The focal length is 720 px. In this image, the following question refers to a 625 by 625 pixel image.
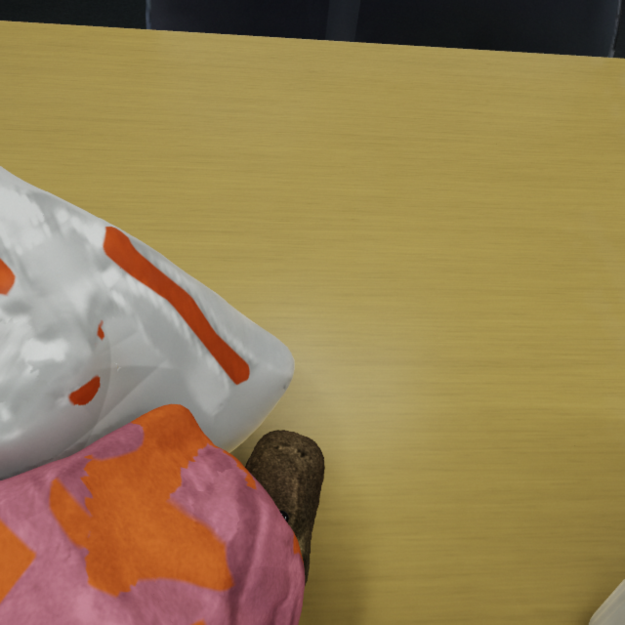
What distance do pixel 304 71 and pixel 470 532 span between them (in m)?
0.44

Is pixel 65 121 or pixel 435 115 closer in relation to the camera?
pixel 65 121

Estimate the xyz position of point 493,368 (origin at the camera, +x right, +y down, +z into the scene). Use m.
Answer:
(0.110, 0.034, 0.436)

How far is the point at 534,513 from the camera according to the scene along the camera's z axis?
374 mm

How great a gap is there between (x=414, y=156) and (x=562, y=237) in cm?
13.3

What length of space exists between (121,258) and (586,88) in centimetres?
54.6

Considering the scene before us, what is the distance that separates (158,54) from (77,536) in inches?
21.16

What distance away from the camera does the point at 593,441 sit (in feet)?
1.34

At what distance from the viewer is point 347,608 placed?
331 millimetres

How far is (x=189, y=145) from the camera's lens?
0.56 meters

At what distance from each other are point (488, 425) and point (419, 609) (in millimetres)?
116

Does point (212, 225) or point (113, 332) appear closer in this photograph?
point (113, 332)

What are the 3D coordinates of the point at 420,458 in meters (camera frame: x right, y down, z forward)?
(0.059, 0.079, 0.389)

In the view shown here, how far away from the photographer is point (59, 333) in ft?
0.80

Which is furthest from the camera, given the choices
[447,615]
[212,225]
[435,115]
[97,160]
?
[435,115]

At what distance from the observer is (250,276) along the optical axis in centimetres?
46.8

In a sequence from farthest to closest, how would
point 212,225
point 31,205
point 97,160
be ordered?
point 97,160 > point 212,225 > point 31,205

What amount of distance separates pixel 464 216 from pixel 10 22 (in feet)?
1.48

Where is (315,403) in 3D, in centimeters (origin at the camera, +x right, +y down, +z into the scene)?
(0.2, 5.2, 40.6)

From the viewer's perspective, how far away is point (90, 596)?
0.19 metres

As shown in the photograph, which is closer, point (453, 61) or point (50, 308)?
point (50, 308)

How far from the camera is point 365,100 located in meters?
0.63

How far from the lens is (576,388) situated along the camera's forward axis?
0.43m
